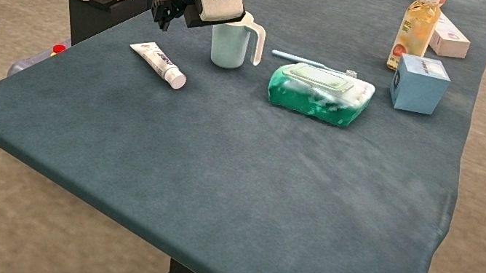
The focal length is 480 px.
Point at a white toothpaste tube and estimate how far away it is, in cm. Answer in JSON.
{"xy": [163, 62], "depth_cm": 91.6}
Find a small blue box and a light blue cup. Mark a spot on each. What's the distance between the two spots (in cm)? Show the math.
Small blue box: pixel (425, 77), depth: about 88.7 cm
Light blue cup: pixel (231, 34), depth: about 93.4 cm
Gap across the image: about 36.2 cm
Depth gap = 93.4 - 88.7 = 4.7 cm
Total distance = sqrt(gap across the image^2 + depth gap^2) = sqrt(36.2^2 + 4.7^2) = 36.5 cm
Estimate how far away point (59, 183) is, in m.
0.707
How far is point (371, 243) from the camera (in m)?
0.655
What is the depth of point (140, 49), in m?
0.986
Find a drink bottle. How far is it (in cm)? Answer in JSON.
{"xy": [417, 22], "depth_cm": 98.6}
